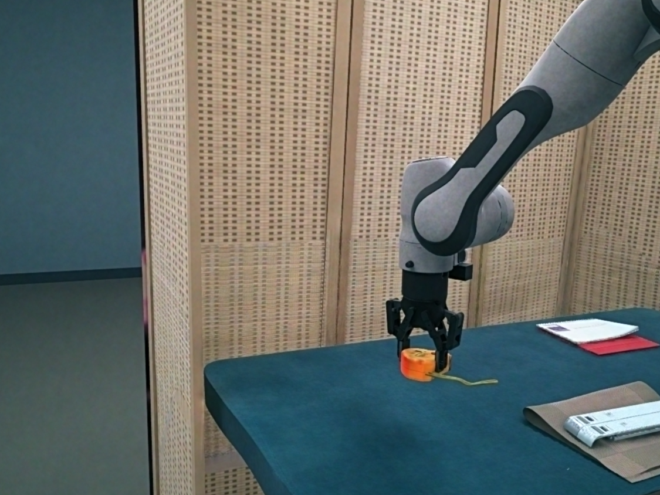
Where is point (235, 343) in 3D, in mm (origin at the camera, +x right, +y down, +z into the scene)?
(-252, 255, 1672)

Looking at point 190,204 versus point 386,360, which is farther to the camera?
point 386,360

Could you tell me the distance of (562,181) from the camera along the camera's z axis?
2198mm

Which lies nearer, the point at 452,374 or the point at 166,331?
the point at 452,374

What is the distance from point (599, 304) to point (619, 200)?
1.212ft

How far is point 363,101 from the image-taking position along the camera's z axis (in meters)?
1.693

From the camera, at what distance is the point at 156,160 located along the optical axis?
1387 millimetres

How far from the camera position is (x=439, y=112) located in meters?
1.807

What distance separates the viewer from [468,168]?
82.2 centimetres

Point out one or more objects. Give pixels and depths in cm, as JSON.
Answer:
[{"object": "white folded stand", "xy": [591, 431], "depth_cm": 102.2}]

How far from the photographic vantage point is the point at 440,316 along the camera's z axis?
3.287 ft

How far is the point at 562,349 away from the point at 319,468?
2.675 ft

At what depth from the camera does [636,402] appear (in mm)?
1172

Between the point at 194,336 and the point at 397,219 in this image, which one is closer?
the point at 194,336

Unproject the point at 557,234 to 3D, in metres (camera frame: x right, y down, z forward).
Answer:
(0.816, -0.048, 2.240)

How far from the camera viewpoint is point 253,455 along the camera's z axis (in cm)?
101.2

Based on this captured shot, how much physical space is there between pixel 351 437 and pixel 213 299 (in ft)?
2.330

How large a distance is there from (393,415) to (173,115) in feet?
2.294
